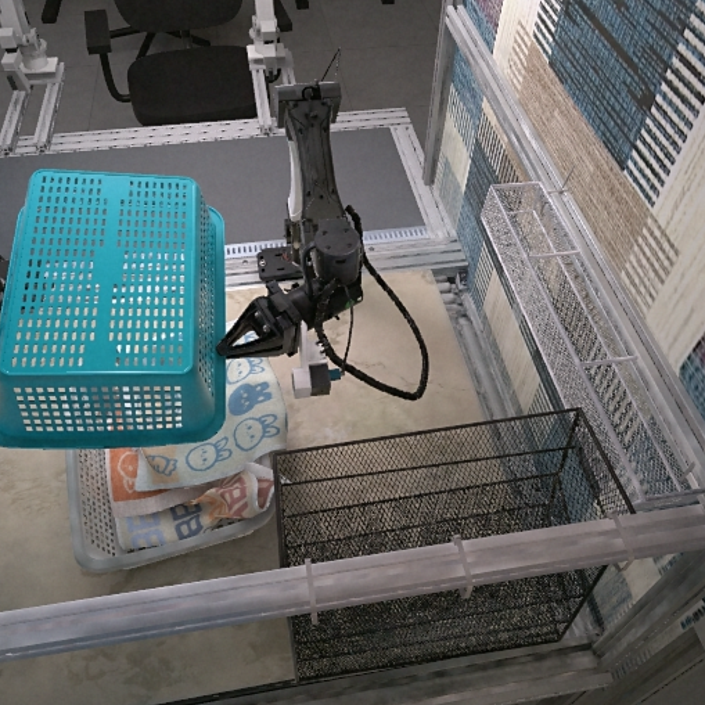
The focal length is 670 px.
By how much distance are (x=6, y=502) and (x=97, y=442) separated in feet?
1.19

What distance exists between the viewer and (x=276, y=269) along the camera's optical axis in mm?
1304

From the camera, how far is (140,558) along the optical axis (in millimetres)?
847

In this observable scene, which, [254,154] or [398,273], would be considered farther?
[254,154]

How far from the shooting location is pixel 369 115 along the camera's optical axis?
1.70 metres

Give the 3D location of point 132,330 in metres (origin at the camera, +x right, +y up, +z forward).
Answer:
(-0.236, 0.024, 0.715)

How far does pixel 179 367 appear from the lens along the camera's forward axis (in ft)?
2.31

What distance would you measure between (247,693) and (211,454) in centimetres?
31.2

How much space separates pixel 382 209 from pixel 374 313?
30.9 cm

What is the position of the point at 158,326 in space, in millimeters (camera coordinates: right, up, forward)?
(-210, 29, 723)

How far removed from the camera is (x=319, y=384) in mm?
817

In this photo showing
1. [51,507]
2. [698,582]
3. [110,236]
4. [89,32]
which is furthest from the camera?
[89,32]

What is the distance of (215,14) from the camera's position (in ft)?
7.78

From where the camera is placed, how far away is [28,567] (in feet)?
3.10

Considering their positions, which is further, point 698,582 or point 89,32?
point 89,32

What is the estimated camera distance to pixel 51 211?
76.4 centimetres

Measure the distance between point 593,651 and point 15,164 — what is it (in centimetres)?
151.6
